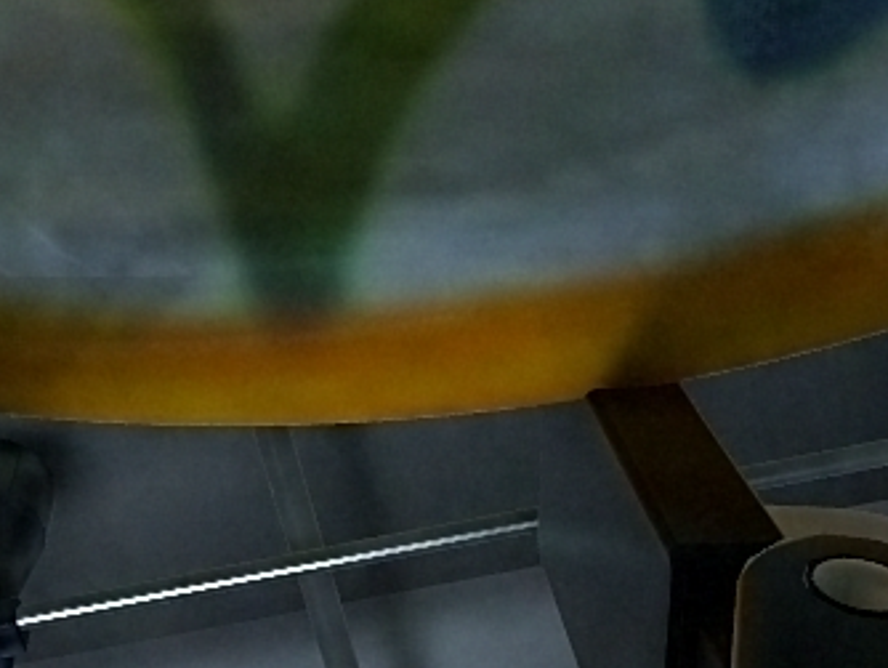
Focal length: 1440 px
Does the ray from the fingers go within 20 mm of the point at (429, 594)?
nope
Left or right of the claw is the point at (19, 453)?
left
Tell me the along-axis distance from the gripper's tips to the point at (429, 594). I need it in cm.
3.3 cm
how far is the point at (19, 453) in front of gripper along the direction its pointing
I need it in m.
0.027 m
